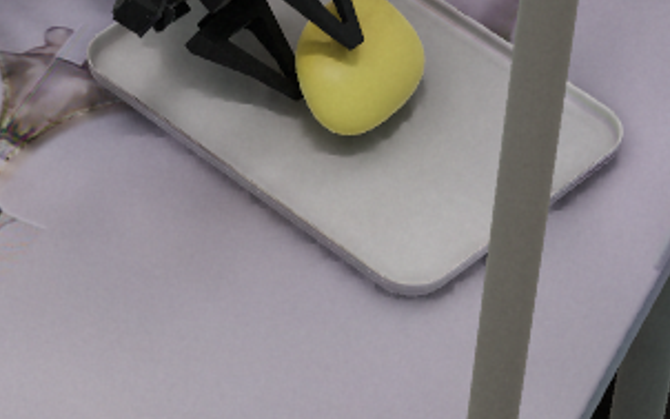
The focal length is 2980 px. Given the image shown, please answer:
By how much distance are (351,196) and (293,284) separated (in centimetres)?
8.2

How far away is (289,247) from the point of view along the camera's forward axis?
5.948ft

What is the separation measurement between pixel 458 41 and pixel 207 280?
0.271 meters

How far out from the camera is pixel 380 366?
1747mm

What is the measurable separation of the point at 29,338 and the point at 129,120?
0.643ft

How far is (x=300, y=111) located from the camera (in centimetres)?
189.4

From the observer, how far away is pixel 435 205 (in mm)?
1841

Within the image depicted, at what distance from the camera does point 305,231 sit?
71.78 inches

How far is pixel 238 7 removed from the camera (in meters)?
1.891

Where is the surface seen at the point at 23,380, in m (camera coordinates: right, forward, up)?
(-0.181, 1.726, -0.099)

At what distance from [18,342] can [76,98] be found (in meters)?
0.213

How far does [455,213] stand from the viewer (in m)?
1.836

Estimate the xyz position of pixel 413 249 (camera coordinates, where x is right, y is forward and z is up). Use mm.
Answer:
(48, 1813, -24)

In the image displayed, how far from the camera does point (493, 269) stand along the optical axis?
4.282 feet

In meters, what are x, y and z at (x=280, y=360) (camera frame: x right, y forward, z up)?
(-0.032, 1.747, -0.088)

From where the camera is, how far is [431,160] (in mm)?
1869
